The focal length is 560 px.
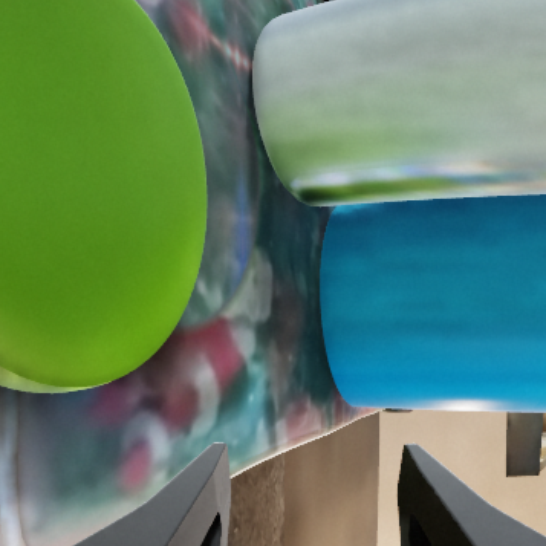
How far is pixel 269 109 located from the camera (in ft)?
0.908

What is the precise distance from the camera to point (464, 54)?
0.230 metres

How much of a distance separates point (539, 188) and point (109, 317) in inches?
8.71

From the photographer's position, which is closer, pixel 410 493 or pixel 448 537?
pixel 448 537

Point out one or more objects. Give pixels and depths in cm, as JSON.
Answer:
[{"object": "lime green lid", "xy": [22, 225], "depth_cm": 13.1}, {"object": "white tub", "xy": [360, 87], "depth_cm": 25.4}]

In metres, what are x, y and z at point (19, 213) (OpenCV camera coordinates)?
(-0.064, -0.016, 0.131)

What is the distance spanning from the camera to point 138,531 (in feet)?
0.218

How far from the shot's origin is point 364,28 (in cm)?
25.3

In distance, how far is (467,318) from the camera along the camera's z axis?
311 millimetres

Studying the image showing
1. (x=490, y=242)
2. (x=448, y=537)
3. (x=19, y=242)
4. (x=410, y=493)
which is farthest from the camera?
(x=490, y=242)

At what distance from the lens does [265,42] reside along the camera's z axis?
0.923 ft

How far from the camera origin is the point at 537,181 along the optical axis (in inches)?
10.08

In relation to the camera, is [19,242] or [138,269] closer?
[19,242]

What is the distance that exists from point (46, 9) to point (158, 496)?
0.134 m

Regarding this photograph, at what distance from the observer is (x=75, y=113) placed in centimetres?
15.1

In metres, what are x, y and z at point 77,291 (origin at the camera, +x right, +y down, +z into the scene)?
(-0.054, 0.005, 0.148)

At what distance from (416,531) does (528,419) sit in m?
0.660

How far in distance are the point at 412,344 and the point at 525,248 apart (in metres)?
0.090
